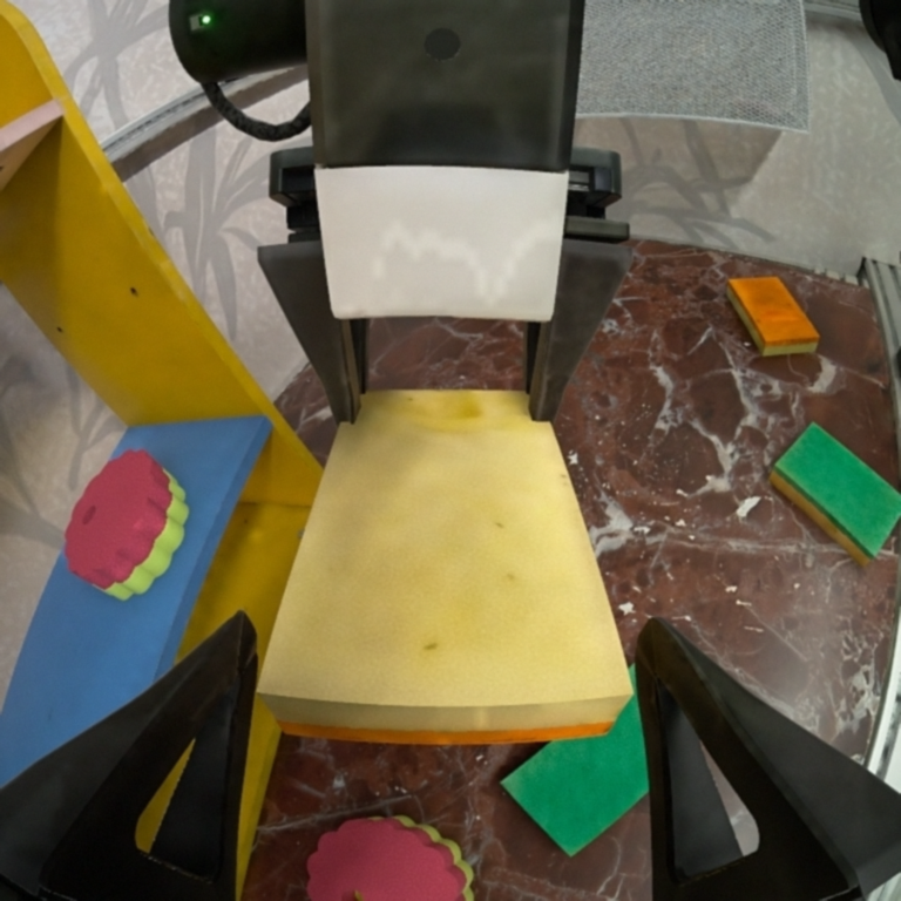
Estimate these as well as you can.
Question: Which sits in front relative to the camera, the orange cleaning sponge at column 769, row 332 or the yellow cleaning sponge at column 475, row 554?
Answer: The yellow cleaning sponge

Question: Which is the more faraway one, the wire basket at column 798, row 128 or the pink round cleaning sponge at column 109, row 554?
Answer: The wire basket

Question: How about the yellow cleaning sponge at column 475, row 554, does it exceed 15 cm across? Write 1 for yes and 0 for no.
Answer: 0

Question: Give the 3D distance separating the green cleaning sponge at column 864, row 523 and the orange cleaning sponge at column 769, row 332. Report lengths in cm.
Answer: 22.7 cm

